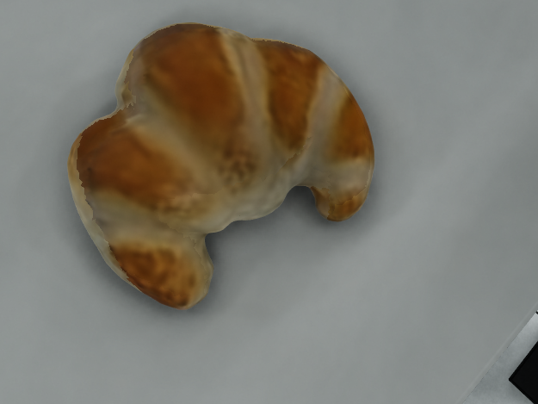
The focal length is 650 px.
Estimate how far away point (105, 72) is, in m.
0.249
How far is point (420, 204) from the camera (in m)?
0.247
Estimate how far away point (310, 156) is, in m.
0.221
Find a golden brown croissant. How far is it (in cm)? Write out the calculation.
Location: (249, 111)
Endpoints: (81, 220), (338, 75)
Size in the image = √((338 - 81)² + (220 - 75)²) = 295 px
True size ≈ 9.9 cm
Depth = focal length × true size / size in the image = 650 × 9.9 / 295 = 21.8 cm
